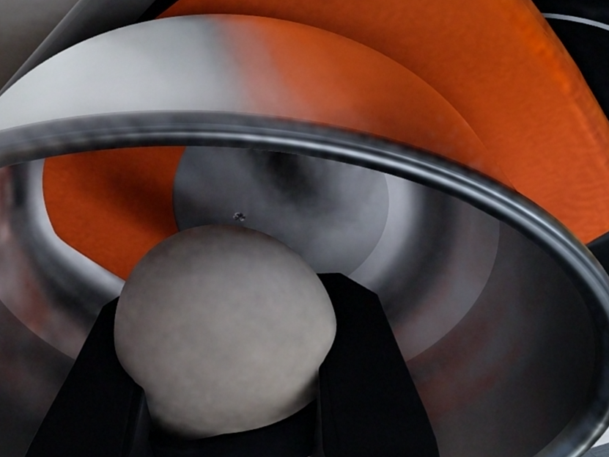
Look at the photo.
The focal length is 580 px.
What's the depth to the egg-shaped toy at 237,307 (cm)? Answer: About 8.3 cm.
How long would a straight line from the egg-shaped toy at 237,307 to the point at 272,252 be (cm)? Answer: About 1.1 cm.
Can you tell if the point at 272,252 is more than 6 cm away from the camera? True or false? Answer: True.
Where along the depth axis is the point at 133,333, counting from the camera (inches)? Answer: About 3.4 in.
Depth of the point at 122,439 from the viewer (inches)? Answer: About 3.3 in.
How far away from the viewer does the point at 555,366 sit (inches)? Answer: About 3.9 in.
